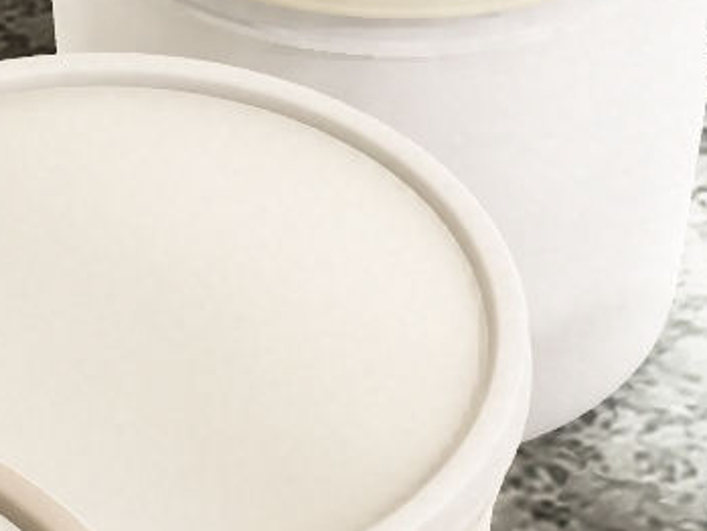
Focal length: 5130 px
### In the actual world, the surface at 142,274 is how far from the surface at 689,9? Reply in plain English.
As the crow flies, the surface at 142,274 to the surface at 689,9 is 0.20 m.

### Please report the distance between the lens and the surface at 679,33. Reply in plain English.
Looking through the camera, the surface at 679,33 is about 1.25 m away.

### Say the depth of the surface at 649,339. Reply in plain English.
In camera coordinates, the surface at 649,339 has a depth of 1.33 m.

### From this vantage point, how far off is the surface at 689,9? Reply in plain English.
The surface at 689,9 lies at roughly 1.25 m from the camera.

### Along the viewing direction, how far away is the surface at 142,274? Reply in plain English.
The depth of the surface at 142,274 is 1.11 m.

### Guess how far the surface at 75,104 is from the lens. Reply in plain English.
The surface at 75,104 sits 1.16 m from the camera.

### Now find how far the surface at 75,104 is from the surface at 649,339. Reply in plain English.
Measured in 3D, the distance from the surface at 649,339 to the surface at 75,104 is 0.23 m.

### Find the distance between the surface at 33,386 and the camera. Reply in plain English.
The photo places the surface at 33,386 at a depth of 1.08 m.

